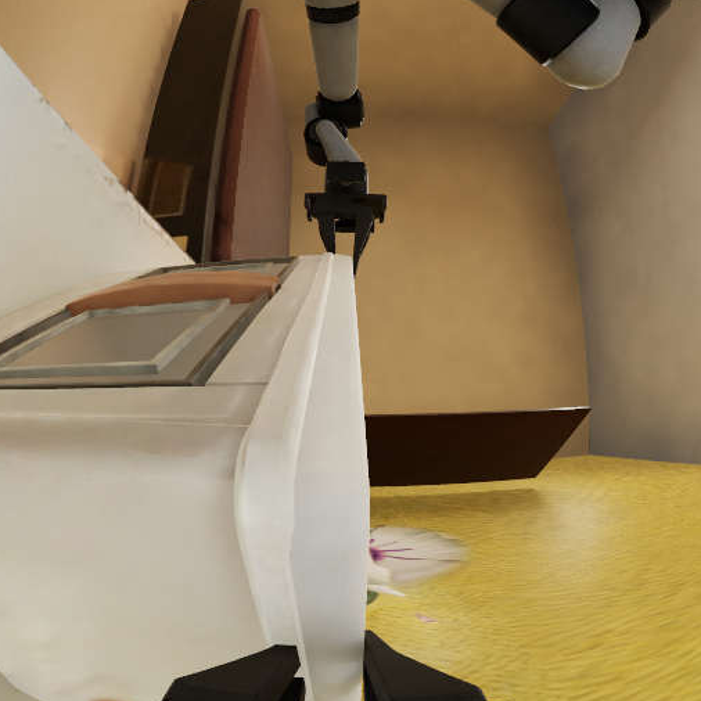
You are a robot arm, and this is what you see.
Prompt: Report the depth difference of pixel (x=230, y=169) with respect to the lidded container @ (x=331, y=524).
Response: 164.8 cm

Prompt: Tell me: pixel (x=147, y=394) or the dark brown panel @ (x=401, y=450), which is nearer the camera?
Response: Pixel (x=147, y=394)

Prompt: Please estimate how far the dark brown panel @ (x=401, y=450) lies from the lidded container @ (x=331, y=524).
Response: 192.5 cm

